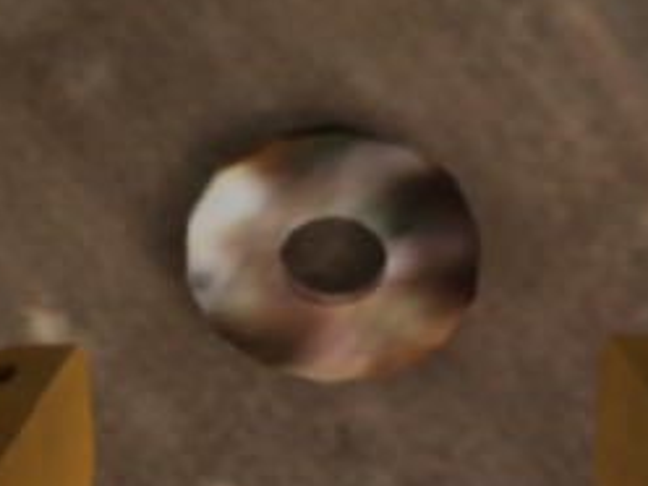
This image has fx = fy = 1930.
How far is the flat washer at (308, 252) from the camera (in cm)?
19.2
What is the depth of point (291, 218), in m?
0.19
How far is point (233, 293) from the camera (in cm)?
19.7
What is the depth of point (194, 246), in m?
0.20
